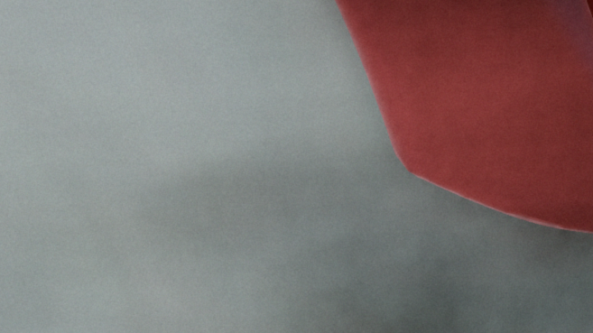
point (383,106) z-depth:
62 mm.
depth to point (416,154):
62 mm.
range to point (511,211):
68 mm.
range to point (519,145):
61 mm.
depth at point (455,97):
57 mm.
est. distance point (455,97) to point (519,145):
11 mm.
range to point (539,135):
60 mm.
